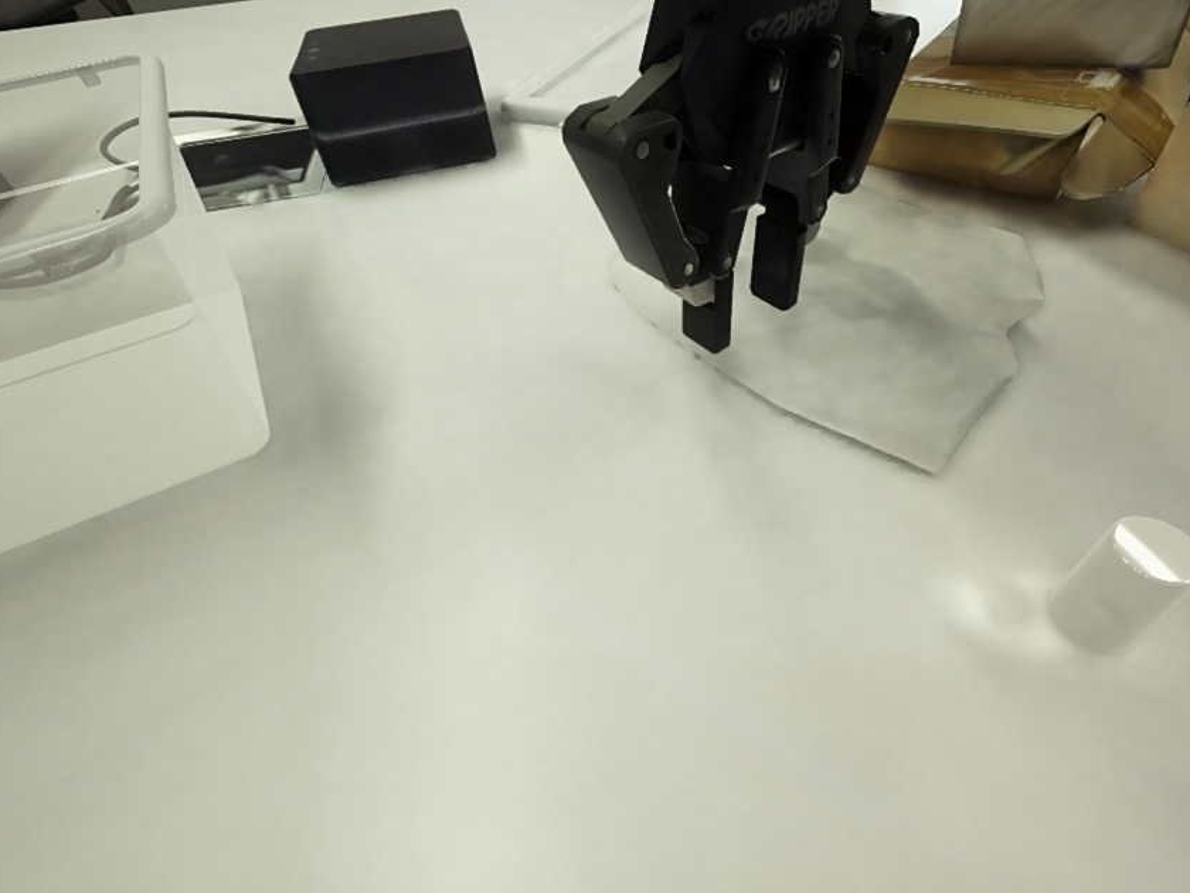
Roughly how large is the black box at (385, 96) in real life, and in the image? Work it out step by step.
True size ≈ 11.7 cm
Endpoints: (301, 113), (480, 79)
Size in the image = sqrt((480 - 301)^2 + (113 - 79)^2) = 182 px
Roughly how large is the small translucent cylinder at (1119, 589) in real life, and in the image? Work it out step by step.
True size ≈ 4.4 cm
Endpoints: (1068, 640), (1179, 530)
Size in the image = sqrt((1179 - 1068)^2 + (640 - 530)^2) = 156 px
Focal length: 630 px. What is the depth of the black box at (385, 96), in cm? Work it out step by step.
Distance = focal length * true size / size in the image = 630 * 11.7 / 182 = 40.5 cm
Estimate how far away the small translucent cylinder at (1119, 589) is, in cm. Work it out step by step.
Distance = focal length * true size / size in the image = 630 * 4.4 / 156 = 17.8 cm
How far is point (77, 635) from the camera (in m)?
0.218
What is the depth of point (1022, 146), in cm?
35.6
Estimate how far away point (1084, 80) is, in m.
0.349
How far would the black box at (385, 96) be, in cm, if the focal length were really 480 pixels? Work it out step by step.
Distance = focal length * true size / size in the image = 480 * 11.7 / 182 = 30.9 cm
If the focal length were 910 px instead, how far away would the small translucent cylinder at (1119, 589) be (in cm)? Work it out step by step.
Distance = focal length * true size / size in the image = 910 * 4.4 / 156 = 25.7 cm
